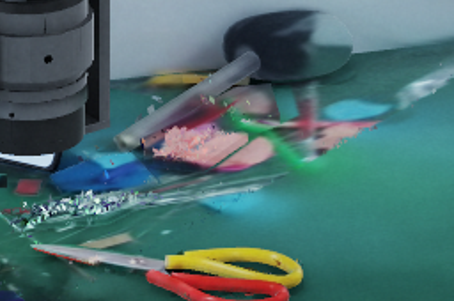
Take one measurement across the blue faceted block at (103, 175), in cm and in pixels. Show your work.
Physical span ≈ 9.2 cm
Opposite edges: (55, 182), (148, 170)
Apparent span = √((148 − 55)² + (182 − 170)²) = 94 px
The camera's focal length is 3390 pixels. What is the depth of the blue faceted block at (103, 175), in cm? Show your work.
Depth = focal length × physical span ÷ apparent span = 3390 × 9.2 ÷ 94 = 331.8 cm
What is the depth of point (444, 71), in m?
3.421
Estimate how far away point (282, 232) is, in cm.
308.3
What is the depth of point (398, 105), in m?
3.345
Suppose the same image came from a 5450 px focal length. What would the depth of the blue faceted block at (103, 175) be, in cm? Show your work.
Depth = focal length × physical span ÷ apparent span = 5450 × 9.2 ÷ 94 = 533.4 cm
